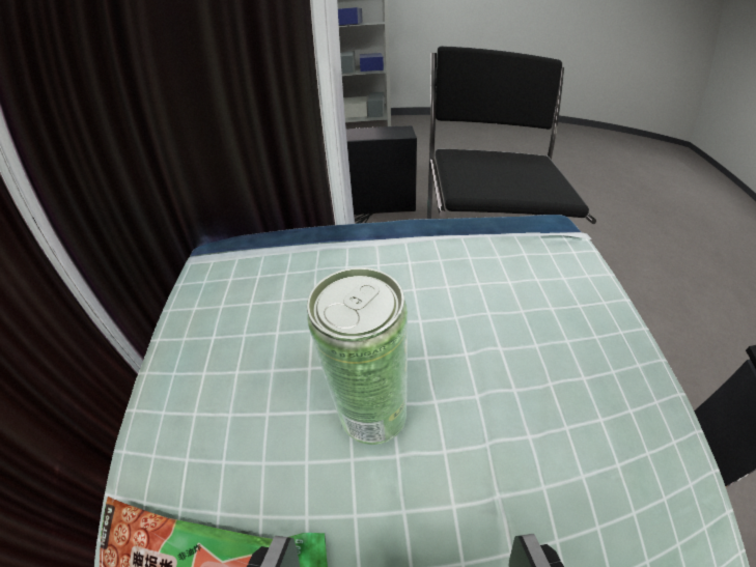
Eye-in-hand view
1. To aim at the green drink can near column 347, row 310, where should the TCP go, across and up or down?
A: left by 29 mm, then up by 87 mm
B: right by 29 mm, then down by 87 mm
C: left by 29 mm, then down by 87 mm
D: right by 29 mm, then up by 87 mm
A
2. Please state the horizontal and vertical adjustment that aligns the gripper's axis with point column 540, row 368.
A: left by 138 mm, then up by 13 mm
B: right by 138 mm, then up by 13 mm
B
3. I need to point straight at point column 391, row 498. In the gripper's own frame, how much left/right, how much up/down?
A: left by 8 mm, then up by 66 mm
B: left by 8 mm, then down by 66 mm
B
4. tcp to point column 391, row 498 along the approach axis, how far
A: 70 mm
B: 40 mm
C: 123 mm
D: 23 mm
C
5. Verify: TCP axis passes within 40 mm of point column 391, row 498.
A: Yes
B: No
B
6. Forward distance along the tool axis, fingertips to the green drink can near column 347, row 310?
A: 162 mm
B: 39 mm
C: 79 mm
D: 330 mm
C
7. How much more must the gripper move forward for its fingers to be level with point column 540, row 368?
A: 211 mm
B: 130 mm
A
